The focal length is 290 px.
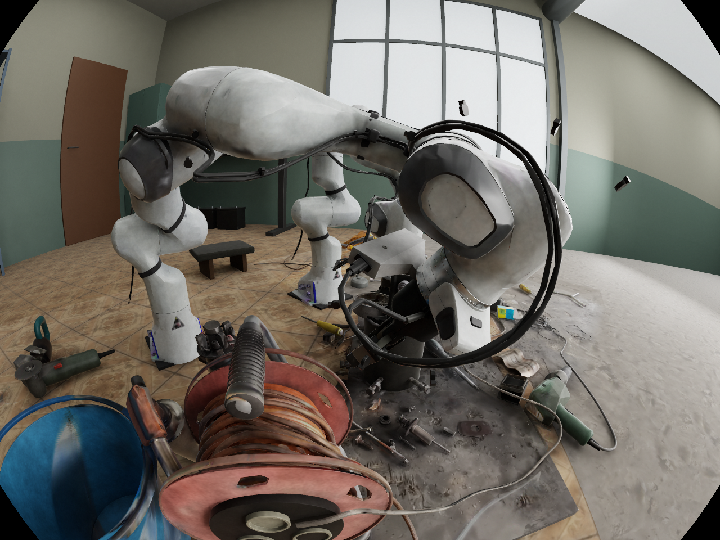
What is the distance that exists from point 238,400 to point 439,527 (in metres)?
0.358

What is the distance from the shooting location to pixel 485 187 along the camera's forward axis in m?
0.215

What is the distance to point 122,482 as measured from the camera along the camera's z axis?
0.813ft

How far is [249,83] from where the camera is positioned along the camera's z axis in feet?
0.770

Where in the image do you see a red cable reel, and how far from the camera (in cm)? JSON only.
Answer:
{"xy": [289, 410], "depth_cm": 27.9}

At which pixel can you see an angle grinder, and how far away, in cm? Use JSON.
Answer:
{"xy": [80, 365], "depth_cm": 47.1}

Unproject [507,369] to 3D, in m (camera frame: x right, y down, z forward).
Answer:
(0.397, 0.268, 0.676)

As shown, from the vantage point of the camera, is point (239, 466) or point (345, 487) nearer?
point (239, 466)

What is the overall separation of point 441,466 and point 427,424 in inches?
4.14

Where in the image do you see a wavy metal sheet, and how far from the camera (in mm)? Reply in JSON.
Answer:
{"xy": [508, 356], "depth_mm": 700}

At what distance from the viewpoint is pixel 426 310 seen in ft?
1.072

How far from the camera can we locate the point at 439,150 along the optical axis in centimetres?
22.2

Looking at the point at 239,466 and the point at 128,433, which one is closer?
the point at 239,466

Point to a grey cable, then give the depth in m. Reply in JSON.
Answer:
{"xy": [382, 512], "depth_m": 0.199}

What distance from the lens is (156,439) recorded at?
212mm

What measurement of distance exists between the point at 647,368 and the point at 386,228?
1.001m

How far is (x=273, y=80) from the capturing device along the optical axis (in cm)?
24.4

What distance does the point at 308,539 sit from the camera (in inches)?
7.55

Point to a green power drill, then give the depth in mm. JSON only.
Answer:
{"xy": [554, 396], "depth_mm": 480}

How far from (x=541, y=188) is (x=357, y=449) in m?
0.480

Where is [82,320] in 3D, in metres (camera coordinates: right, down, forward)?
(-1.070, 0.194, 0.738)
